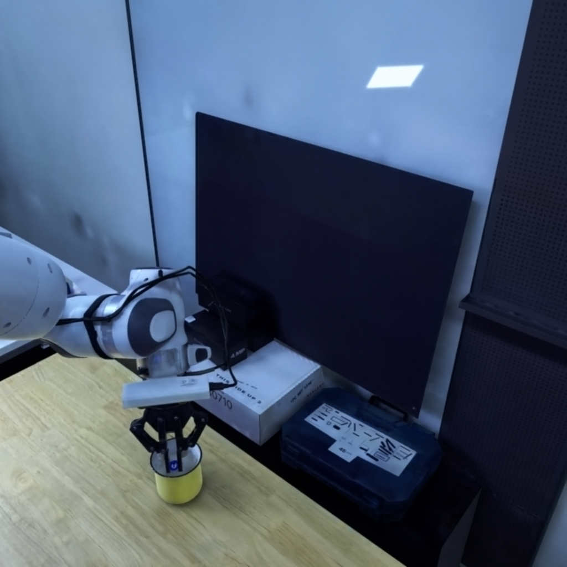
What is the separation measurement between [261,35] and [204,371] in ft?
2.922

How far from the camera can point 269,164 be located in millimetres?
1524

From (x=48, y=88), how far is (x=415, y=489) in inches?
76.37

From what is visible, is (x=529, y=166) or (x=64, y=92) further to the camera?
(x=64, y=92)

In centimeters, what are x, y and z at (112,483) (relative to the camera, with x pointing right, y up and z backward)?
(-33.4, -39.0, -109.4)

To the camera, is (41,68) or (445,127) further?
(41,68)

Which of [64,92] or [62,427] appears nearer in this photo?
[62,427]

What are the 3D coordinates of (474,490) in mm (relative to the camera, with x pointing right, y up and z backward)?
(490, -533, -1440)

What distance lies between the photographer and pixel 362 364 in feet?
4.984

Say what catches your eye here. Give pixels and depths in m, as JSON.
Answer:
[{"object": "tool case", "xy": [352, 434], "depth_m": 1.491}]

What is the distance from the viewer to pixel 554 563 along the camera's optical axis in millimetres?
1454

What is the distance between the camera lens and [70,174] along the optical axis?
7.624 feet

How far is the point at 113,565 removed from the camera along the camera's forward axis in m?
0.948

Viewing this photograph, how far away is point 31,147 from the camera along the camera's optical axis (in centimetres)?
245.8

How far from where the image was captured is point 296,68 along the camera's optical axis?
1.365m

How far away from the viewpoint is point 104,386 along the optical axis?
4.381ft

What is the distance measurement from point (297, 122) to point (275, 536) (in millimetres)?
964

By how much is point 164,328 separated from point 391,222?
674mm
